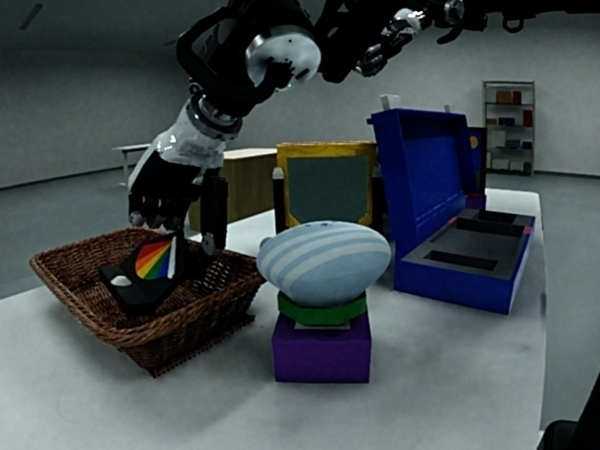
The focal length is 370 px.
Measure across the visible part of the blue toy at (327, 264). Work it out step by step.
True span ≈ 9.8 cm
Edges: (256, 264), (388, 264)
Apparent span = 388 - 256 = 132 px
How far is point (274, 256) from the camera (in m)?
0.247
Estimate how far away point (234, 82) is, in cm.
28.9
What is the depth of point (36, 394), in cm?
21.8
